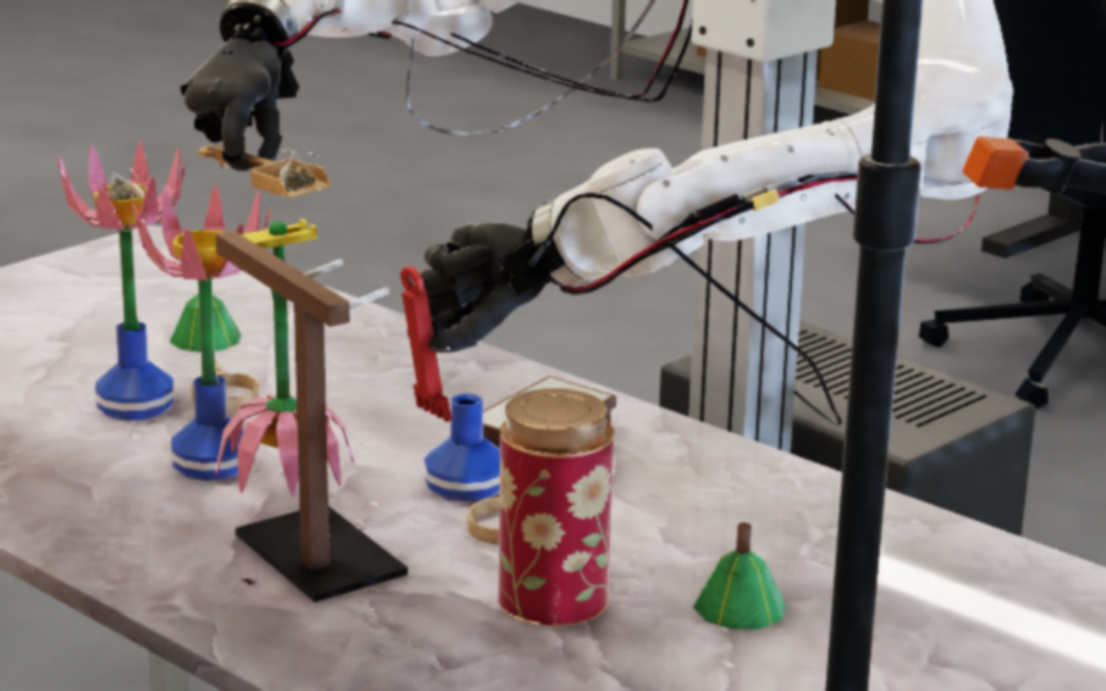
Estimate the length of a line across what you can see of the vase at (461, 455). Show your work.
Real size: about 10.8 cm
Edge pixels: (461, 394), (461, 500)
Size in pixels = 500 - 394 = 106 px
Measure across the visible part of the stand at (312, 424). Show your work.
Real size: about 37.1 cm
Edge pixels: (299, 218), (324, 600)
Size in pixels = sqrt((324 - 299)^2 + (600 - 218)^2) = 383 px
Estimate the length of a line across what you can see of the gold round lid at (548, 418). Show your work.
Real size: about 8.8 cm
Edge pixels: (506, 418), (606, 418)
Size in pixels = 606 - 506 = 100 px
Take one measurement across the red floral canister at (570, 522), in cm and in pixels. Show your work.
Real size: about 9.9 cm
Edge pixels: (499, 522), (610, 523)
Size in pixels = sqrt((610 - 499)^2 + (523 - 522)^2) = 111 px
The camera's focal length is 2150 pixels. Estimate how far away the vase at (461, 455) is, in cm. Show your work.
Distance from the camera = focal length * real size / size in pixels = 2150 * 10.8 / 106 = 219.1 cm
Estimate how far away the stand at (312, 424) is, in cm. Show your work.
Distance from the camera = focal length * real size / size in pixels = 2150 * 37.1 / 383 = 208.3 cm
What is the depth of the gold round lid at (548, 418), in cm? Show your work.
Distance from the camera = focal length * real size / size in pixels = 2150 * 8.8 / 100 = 189.2 cm
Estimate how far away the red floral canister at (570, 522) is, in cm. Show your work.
Distance from the camera = focal length * real size / size in pixels = 2150 * 9.9 / 111 = 191.8 cm
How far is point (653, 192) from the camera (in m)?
1.843
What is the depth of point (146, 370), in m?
2.338
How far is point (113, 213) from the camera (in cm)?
222.0
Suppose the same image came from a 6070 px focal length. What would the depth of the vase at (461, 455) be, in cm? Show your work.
Distance from the camera = focal length * real size / size in pixels = 6070 * 10.8 / 106 = 618.5 cm
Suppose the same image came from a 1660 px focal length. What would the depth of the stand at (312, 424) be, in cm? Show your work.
Distance from the camera = focal length * real size / size in pixels = 1660 * 37.1 / 383 = 160.8 cm
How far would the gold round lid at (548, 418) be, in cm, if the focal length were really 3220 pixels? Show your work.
Distance from the camera = focal length * real size / size in pixels = 3220 * 8.8 / 100 = 283.4 cm
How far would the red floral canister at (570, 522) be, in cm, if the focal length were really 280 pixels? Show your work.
Distance from the camera = focal length * real size / size in pixels = 280 * 9.9 / 111 = 25.0 cm
